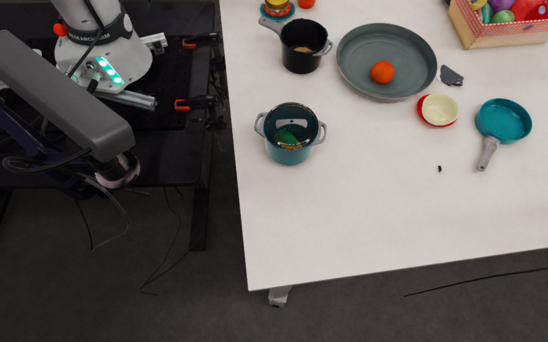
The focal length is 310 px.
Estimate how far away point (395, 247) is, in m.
0.609
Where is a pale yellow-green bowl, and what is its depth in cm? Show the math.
Location: (442, 106)
Edge pixels: (421, 109), (459, 109)
Apparent span = 459 - 421 = 38 px
True span ≈ 8.5 cm
Depth = focal length × true span / apparent span = 310 × 8.5 / 38 = 69.3 cm
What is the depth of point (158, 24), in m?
0.887
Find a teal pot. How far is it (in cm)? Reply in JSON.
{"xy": [294, 155], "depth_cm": 62.9}
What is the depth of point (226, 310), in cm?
125.9
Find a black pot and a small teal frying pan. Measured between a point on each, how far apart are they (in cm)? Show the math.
Black pot: at (303, 61), depth ≈ 74.9 cm
Small teal frying pan: at (512, 116), depth ≈ 73.5 cm
Offset in the image plane ≈ 51.5 cm
Depth offset = 74.9 - 73.5 = 1.4 cm
Straight-line distance = √(offset in the image plane² + depth offset²) = √(51.5² + 1.4²) = 51.5 cm
